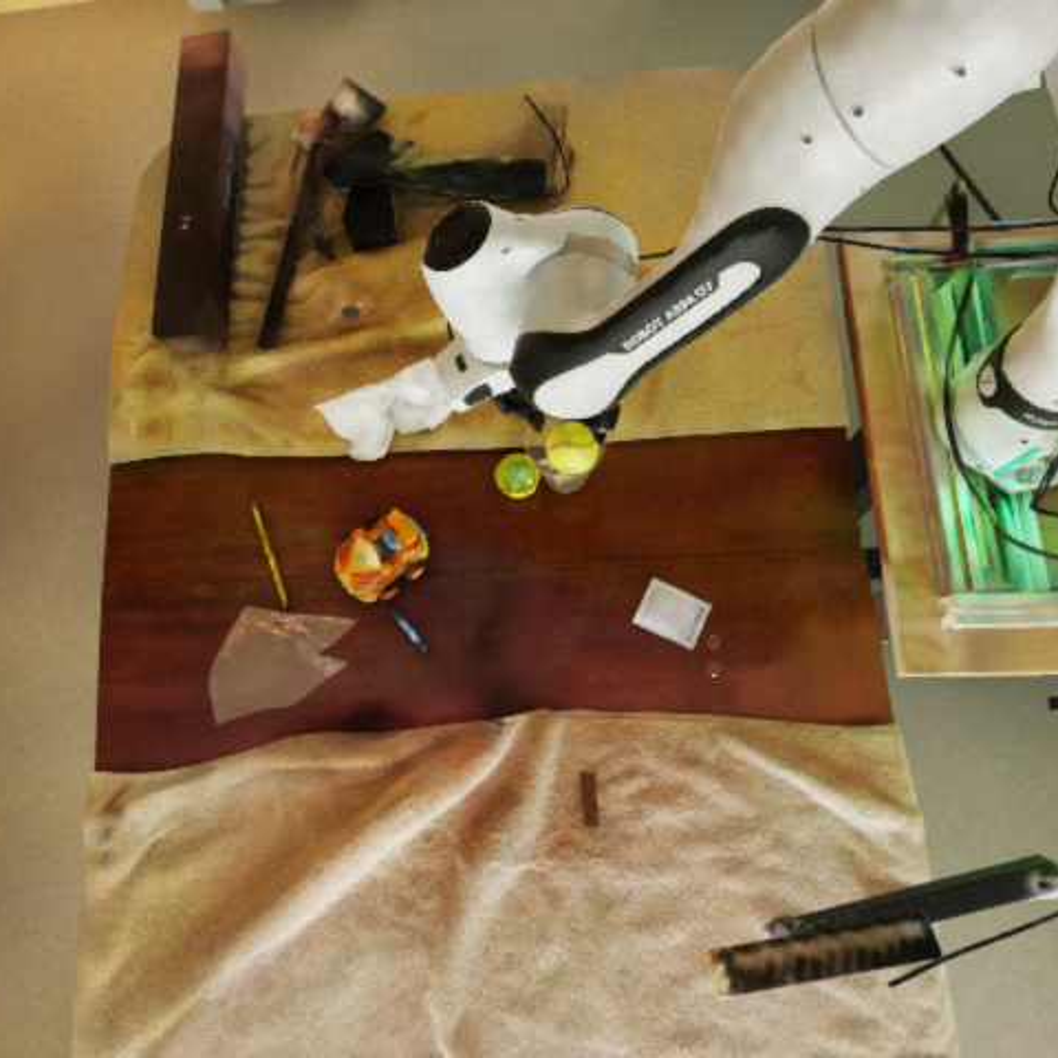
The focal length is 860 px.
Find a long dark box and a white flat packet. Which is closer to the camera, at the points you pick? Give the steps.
Long dark box: pixel (188, 331), depth ≈ 119.6 cm
White flat packet: pixel (682, 616), depth ≈ 106.4 cm
Comparison: 106.4 < 119.6
Answer: white flat packet
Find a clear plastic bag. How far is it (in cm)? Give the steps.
Location: (261, 651)
Edge pixels: (214, 662), (328, 677)
Size in pixels = √((328 - 214)² + (677 - 662)²) = 115 px
Real size ≈ 14.6 cm
Distance = focal length × real size / size in pixels = 860 × 14.6 / 115 = 109.2 cm
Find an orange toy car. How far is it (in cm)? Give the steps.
Location: (371, 567)
Edge pixels: (344, 586), (420, 526)
Size in pixels = √((420 - 344)² + (586 - 526)²) = 97 px
Real size ≈ 12.5 cm
Distance = focal length × real size / size in pixels = 860 × 12.5 / 97 = 110.8 cm
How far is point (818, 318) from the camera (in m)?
1.15
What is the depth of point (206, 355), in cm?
125.1
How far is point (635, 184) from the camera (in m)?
1.24
